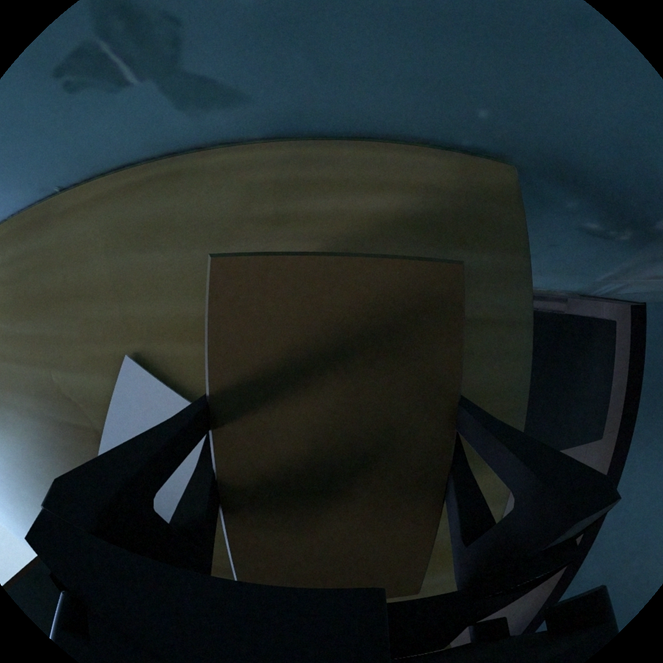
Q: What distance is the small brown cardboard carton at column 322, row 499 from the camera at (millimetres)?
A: 87 mm
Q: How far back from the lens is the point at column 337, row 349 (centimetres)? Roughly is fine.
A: 9 cm
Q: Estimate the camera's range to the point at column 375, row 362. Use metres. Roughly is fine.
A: 0.09 m
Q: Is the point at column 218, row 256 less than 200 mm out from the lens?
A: yes
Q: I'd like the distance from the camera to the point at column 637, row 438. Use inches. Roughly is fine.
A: 32 in
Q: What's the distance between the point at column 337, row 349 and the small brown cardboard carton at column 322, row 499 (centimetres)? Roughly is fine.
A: 5 cm
